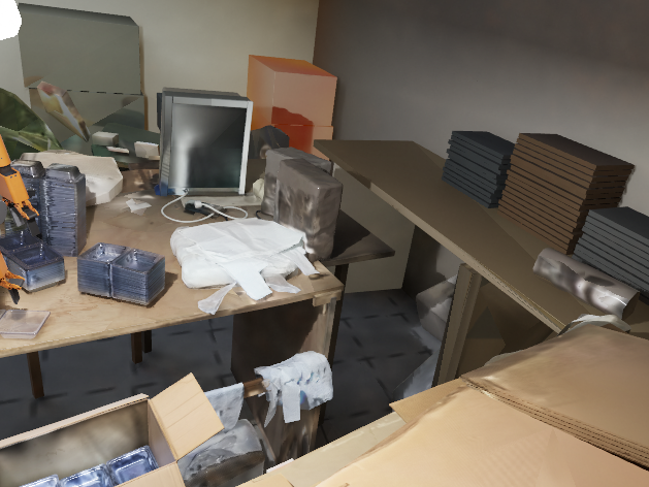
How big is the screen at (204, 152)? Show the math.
Physical size ≈ 44.3 cm
Edge pixels: (203, 194), (208, 90)
Size in pixels = √((208 - 203)² + (194 - 90)²) = 104 px
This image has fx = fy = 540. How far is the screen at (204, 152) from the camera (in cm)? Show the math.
Distance = focal length · physical size / size in pixels = 540 · 44.3 / 104 = 230.0 cm
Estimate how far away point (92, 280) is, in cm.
153.7
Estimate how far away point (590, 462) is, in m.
0.91
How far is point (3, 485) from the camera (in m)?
1.24
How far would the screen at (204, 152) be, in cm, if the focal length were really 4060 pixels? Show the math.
Distance = focal length · physical size / size in pixels = 4060 · 44.3 / 104 = 1729.4 cm
